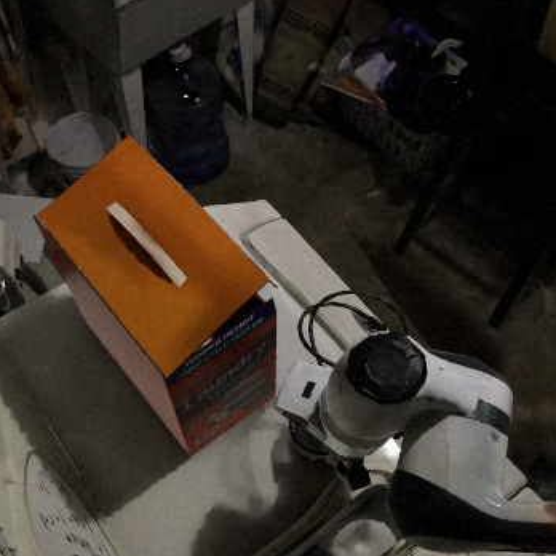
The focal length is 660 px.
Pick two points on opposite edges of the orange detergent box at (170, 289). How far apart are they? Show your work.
Physical span ≈ 39.0 cm
Opposite edges: (81, 175), (260, 405)
Span in the image = √((260 - 81)² + (405 - 175)²) = 291 px
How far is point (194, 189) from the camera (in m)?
2.363
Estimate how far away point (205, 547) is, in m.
0.880
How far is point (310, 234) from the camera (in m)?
2.261
